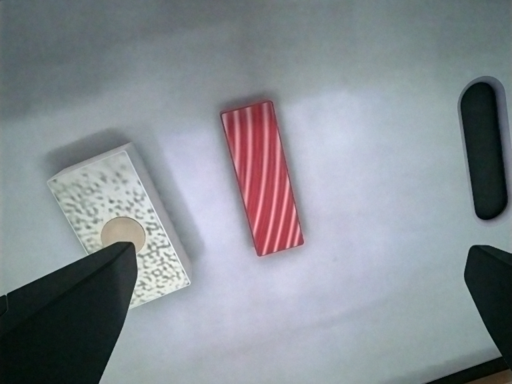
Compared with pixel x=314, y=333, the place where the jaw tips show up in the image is higher.
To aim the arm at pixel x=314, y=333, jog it 0.021 metres right and 0.107 metres down.
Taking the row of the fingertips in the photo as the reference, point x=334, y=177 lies above it.
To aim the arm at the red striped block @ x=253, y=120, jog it 0.014 metres left and 0.019 metres up.
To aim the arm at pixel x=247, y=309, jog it 0.018 metres left and 0.087 metres down.
